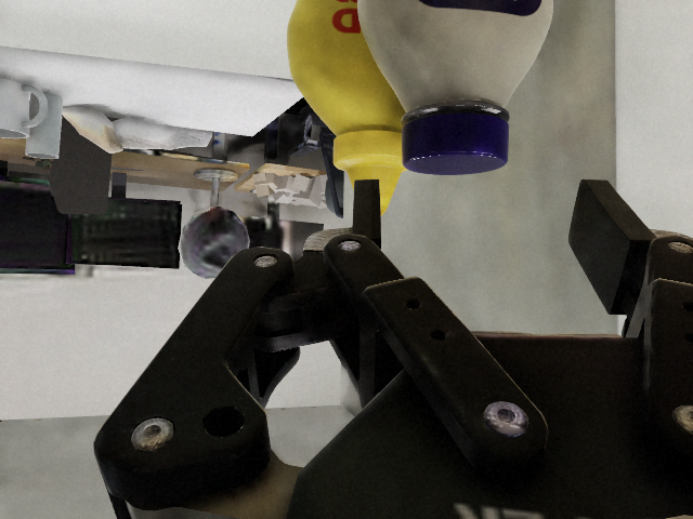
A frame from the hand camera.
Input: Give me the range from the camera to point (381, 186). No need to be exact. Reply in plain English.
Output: Point (381, 186) sits 25cm from the camera.
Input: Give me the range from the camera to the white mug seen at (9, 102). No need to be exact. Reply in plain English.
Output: The white mug seen at (9, 102) sits 80cm from the camera.
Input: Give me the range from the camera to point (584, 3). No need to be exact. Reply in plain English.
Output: Point (584, 3) sits 22cm from the camera.
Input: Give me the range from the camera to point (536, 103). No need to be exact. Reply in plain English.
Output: Point (536, 103) sits 25cm from the camera.
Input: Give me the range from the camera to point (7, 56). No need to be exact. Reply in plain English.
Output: Point (7, 56) sits 72cm from the camera.
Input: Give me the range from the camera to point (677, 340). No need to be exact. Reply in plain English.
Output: Point (677, 340) sits 9cm from the camera.
